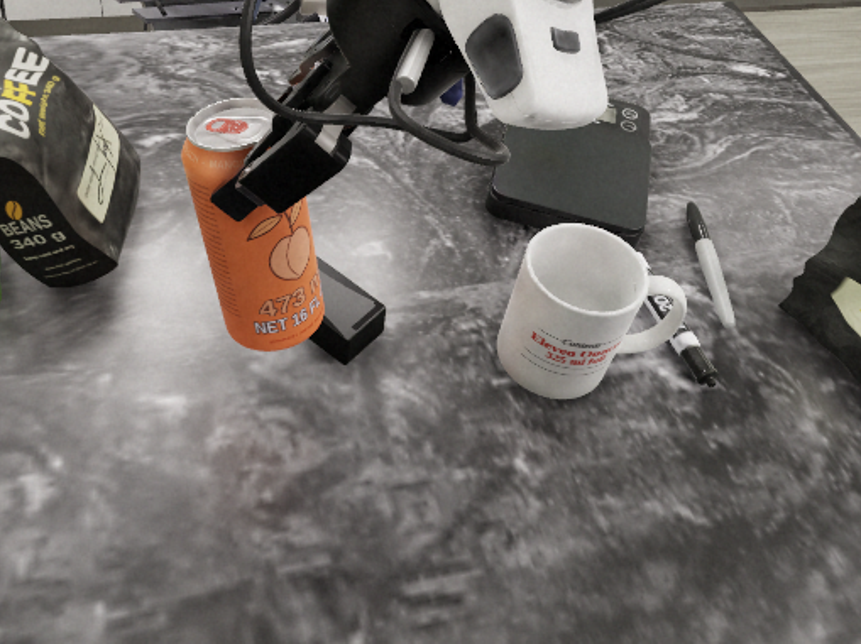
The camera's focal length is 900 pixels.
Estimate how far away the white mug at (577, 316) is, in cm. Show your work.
Real size ≈ 12.1 cm
Opposite edges: (522, 386), (633, 248)
Apparent size = √((633 − 522)² + (386 − 248)²) = 177 px
Distance = focal length × real size ÷ apparent size = 900 × 12.1 ÷ 177 = 61.5 cm
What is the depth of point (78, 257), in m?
0.617
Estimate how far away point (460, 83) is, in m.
0.469
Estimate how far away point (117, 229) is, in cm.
64.3
